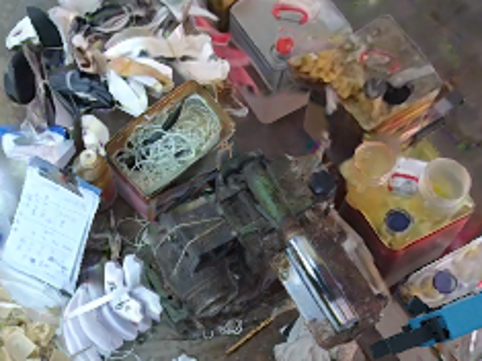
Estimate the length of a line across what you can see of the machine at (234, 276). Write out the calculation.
Physical span ≈ 34.8 cm
Edge pixels: (162, 311), (334, 229)
Span in pixels = √((334 − 162)² + (311 − 229)²) = 191 px
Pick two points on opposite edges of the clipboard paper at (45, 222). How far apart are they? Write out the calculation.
Physical span ≈ 15.1 cm
Edge pixels: (16, 213), (88, 235)
Span in pixels = √((88 − 16)² + (235 − 213)²) = 75 px
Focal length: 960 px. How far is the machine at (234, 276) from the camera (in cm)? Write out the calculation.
Depth = focal length × physical span ÷ span in pixels = 960 × 34.8 ÷ 191 = 174.9 cm
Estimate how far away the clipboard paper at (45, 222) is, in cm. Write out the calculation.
Depth = focal length × physical span ÷ span in pixels = 960 × 15.1 ÷ 75 = 193.3 cm
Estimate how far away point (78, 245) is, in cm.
181.7
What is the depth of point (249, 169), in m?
1.64
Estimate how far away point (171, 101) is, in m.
1.86
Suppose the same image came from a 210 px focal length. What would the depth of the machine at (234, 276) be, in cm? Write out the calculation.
Depth = focal length × physical span ÷ span in pixels = 210 × 34.8 ÷ 191 = 38.3 cm
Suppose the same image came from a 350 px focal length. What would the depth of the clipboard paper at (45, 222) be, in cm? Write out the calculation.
Depth = focal length × physical span ÷ span in pixels = 350 × 15.1 ÷ 75 = 70.5 cm
